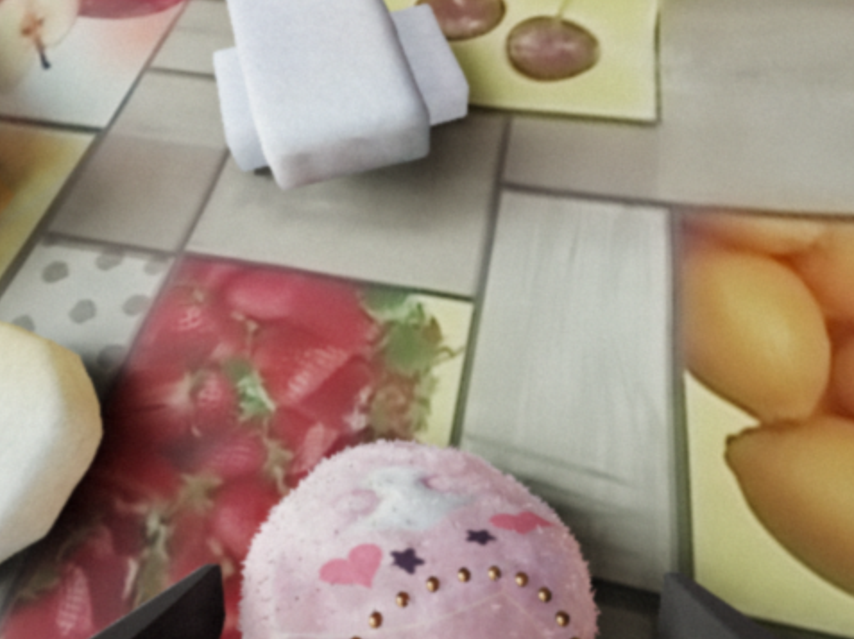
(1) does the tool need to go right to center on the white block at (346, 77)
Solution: nope
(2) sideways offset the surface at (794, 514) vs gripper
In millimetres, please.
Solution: Maybe 88 mm to the right.
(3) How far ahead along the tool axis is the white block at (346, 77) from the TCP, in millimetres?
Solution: Close to 82 mm.
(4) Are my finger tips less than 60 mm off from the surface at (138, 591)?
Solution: nope
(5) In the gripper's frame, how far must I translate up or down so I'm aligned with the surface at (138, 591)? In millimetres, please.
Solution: Move the gripper 23 mm down.
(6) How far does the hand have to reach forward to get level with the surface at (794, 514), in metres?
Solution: 0.029 m or so.
